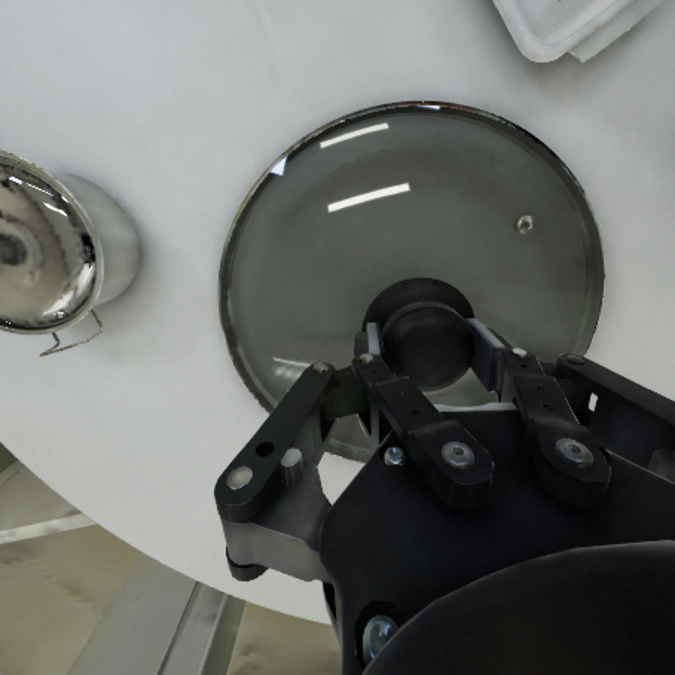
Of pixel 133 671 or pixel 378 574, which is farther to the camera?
pixel 133 671

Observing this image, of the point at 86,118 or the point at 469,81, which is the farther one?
the point at 86,118

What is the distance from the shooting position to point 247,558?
0.079 metres

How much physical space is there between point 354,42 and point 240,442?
0.947 feet

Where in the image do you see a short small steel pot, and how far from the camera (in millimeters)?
(113,275), 185 millimeters

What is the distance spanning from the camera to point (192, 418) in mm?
255

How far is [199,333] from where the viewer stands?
22.2 cm

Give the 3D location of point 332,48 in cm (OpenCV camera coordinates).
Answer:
(-0.3, -16.6, 13.7)

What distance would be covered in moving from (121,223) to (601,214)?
12.06 inches

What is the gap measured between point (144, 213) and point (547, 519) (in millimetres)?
239

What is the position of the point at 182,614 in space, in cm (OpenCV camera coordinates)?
(-25.7, 45.0, 62.1)

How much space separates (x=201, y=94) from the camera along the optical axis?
0.153m

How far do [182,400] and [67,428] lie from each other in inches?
3.84

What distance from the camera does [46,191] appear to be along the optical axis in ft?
0.491

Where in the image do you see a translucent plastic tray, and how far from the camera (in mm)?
(586, 49), 114 mm

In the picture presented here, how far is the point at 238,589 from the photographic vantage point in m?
0.339

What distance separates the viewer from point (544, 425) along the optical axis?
72 millimetres

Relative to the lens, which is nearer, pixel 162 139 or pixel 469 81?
pixel 469 81

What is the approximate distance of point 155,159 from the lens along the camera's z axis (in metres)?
0.171
